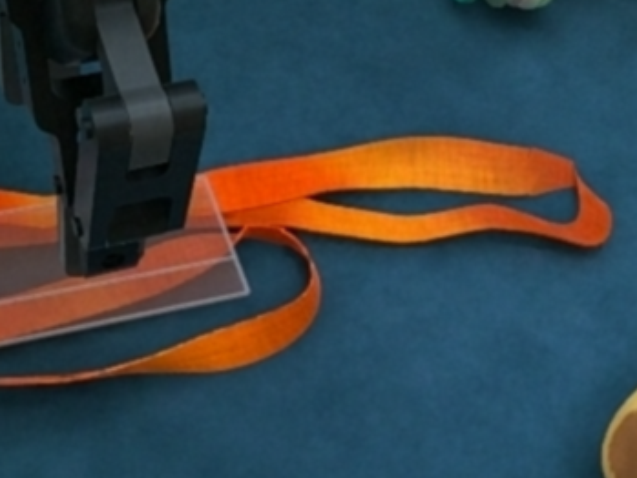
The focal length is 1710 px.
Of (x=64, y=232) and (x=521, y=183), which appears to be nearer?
(x=64, y=232)

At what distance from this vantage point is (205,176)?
0.55 meters

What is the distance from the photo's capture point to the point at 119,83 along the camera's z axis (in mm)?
369

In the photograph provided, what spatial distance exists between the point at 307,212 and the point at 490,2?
116 millimetres

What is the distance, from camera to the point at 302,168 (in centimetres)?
55.8

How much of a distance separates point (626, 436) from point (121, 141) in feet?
0.59

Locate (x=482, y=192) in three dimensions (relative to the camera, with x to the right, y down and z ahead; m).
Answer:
(0.054, -0.015, 0.563)

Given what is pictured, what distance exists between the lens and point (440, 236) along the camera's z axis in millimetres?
547

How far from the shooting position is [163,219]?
41.1cm

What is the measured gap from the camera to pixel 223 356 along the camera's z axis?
0.51 meters

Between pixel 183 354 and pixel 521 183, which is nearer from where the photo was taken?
pixel 183 354

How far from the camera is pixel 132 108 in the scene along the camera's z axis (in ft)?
1.20

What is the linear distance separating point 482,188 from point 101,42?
8.47 inches

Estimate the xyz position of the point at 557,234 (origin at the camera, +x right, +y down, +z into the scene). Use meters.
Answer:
(0.077, -0.001, 0.547)

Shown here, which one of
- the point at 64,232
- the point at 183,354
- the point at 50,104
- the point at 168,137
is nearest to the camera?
the point at 168,137

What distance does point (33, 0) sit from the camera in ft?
1.29

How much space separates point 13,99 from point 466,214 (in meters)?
0.15
